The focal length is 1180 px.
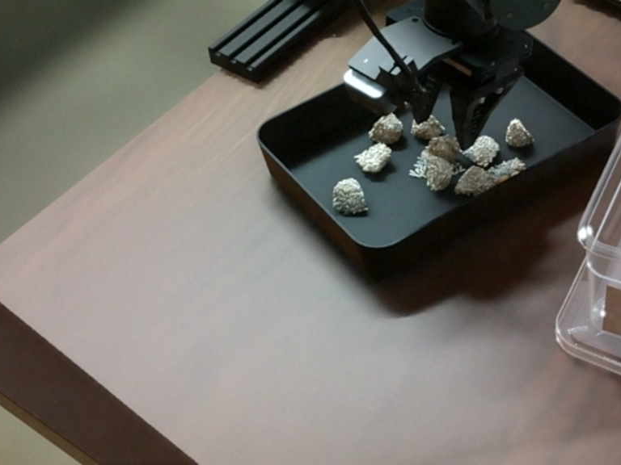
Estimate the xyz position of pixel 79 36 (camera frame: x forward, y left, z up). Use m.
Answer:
(2.481, 0.480, 0.408)

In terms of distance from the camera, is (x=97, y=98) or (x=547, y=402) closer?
(x=547, y=402)

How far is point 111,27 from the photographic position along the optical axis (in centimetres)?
249.2

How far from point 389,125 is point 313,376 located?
0.255m

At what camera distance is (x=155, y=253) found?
969mm

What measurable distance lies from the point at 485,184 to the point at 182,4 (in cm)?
167.6

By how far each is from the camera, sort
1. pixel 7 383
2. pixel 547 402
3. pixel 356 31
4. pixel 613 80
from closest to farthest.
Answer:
pixel 547 402
pixel 7 383
pixel 613 80
pixel 356 31

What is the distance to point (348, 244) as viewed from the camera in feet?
3.008

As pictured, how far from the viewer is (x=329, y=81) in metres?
1.100

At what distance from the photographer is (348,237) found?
0.904 metres

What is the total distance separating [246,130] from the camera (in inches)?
41.87

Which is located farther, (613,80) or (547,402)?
(613,80)

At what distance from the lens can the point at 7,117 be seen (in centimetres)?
231.9

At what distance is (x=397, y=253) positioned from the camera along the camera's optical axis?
899 millimetres

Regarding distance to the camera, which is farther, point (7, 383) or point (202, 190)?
point (202, 190)

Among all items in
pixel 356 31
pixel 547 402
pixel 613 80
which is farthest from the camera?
pixel 356 31

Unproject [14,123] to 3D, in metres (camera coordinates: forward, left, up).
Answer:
(2.305, 0.571, 0.211)

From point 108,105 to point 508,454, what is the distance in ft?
5.411

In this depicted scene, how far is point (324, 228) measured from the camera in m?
0.955

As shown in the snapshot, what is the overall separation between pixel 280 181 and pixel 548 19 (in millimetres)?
331

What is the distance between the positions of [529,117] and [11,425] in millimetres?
1079

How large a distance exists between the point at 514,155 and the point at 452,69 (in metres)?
0.135

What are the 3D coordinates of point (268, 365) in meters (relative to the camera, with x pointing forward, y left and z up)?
(0.877, 0.031, -0.098)
